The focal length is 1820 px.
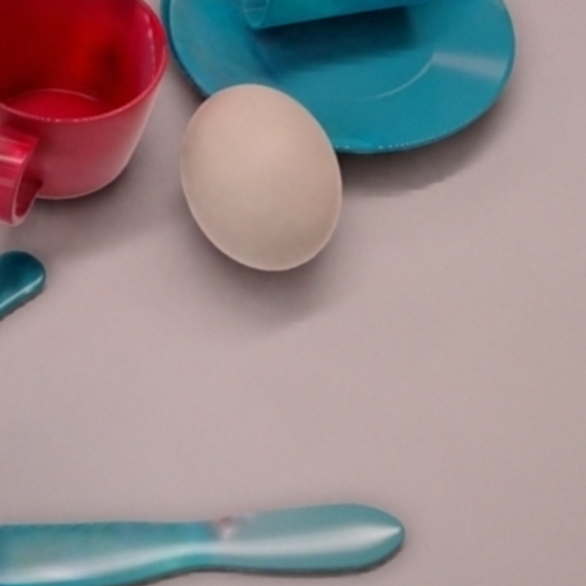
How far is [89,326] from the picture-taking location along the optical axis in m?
0.481

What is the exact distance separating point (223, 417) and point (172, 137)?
0.316ft

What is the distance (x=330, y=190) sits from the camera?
478mm

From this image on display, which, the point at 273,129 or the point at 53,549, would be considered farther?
the point at 273,129

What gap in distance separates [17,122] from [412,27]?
0.468 feet

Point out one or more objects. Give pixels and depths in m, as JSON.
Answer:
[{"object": "egg", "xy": [280, 184], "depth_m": 0.469}, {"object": "teal knife", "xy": [80, 560], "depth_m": 0.435}, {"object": "red mug", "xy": [83, 103], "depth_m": 0.524}]

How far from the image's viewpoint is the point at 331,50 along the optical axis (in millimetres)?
544

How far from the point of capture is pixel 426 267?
0.508 meters

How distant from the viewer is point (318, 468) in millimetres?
464

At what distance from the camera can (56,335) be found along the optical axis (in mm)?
478

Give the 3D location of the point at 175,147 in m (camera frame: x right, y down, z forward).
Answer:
(-0.034, -0.042, 0.523)

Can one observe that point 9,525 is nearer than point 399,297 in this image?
Yes

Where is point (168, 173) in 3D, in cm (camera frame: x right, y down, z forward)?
(-3.5, -3.4, 51.6)

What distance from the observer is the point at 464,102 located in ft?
1.736

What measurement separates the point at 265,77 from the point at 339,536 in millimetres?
151

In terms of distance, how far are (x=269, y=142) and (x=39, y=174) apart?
0.064 metres

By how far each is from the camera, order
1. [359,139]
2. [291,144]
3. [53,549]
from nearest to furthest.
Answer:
[53,549], [291,144], [359,139]

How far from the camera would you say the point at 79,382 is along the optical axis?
18.49 inches
